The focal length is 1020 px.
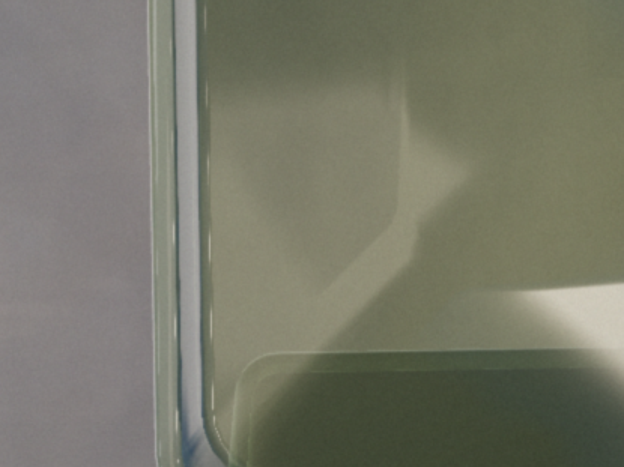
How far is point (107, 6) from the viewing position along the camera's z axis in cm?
9.9

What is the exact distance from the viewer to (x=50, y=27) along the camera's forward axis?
99mm

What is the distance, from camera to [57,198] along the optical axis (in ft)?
0.35

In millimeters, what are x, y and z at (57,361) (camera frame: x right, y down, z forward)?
(-29, 14, 114)

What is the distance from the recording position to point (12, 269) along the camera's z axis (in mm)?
109

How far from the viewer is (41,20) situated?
9.9 cm

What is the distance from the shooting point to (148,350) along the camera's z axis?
114mm

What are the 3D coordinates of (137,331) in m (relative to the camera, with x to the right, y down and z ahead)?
(-0.020, 0.011, 0.113)

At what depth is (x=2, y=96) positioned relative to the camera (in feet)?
0.33

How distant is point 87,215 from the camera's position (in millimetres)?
107

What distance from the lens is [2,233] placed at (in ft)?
0.35
